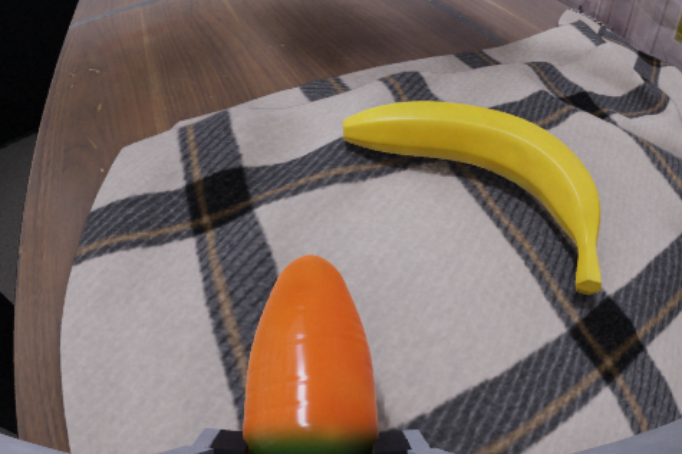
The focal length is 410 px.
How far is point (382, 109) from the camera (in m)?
0.23
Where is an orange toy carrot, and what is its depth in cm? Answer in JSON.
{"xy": [302, 348], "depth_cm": 10.5}
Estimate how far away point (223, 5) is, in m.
0.45
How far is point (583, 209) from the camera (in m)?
0.19
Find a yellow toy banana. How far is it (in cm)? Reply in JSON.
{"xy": [536, 154], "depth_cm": 20.7}
